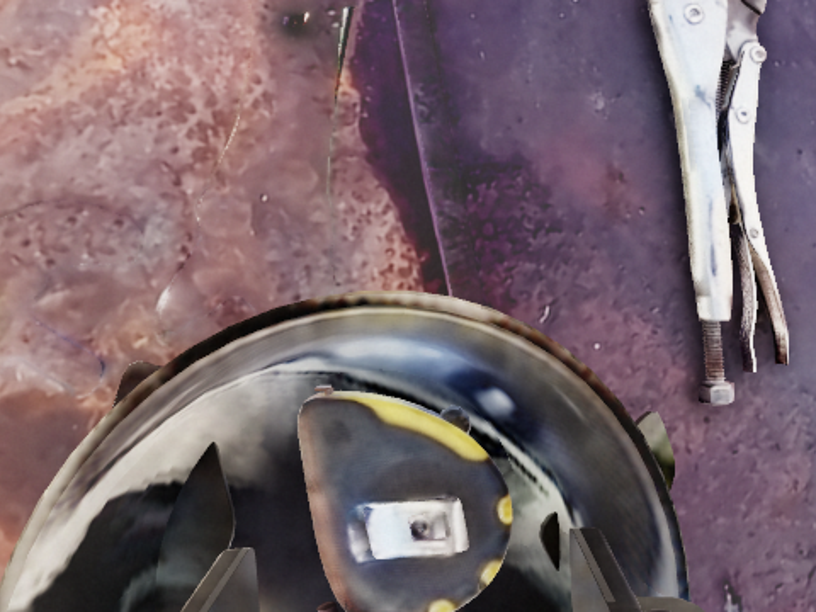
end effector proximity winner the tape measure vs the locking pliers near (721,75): tape measure
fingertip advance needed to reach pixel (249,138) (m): 0.124
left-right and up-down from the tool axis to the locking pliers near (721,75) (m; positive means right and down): (0.140, -0.162)
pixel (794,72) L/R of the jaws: right
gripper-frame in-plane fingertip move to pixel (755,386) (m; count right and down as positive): (0.162, -0.012)
